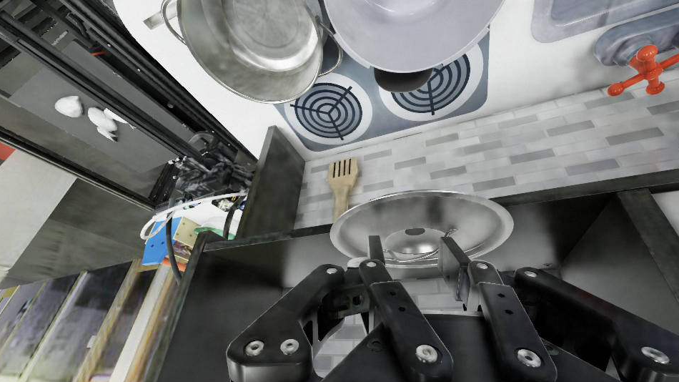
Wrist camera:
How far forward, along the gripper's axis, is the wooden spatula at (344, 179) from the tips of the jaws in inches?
8.4 in

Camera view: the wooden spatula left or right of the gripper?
left

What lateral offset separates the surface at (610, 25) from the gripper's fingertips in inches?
8.2 in right

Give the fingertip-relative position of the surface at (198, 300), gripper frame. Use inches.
6.7 in left / 2.6 in down / 1.4 in forward

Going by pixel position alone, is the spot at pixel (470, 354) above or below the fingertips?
below

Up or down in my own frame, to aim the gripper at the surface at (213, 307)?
down

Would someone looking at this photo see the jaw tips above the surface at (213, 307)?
yes

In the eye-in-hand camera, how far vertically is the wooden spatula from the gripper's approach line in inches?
0.3 in up

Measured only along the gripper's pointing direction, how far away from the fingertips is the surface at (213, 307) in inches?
1.8 in

